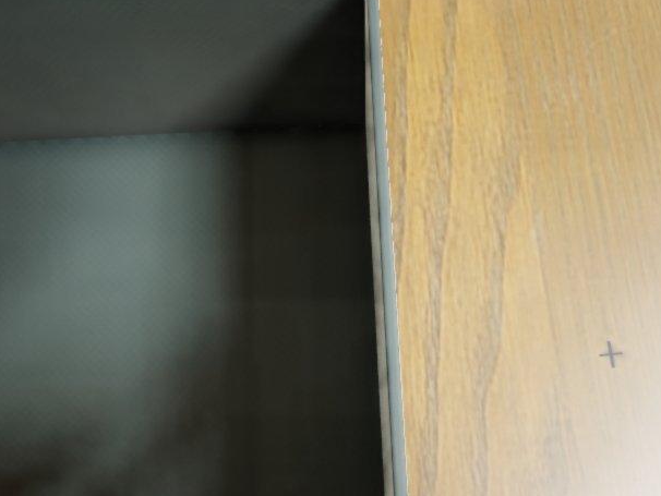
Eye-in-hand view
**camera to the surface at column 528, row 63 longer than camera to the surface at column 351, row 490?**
Yes

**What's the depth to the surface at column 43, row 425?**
Around 192 mm

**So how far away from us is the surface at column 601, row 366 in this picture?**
Around 190 mm

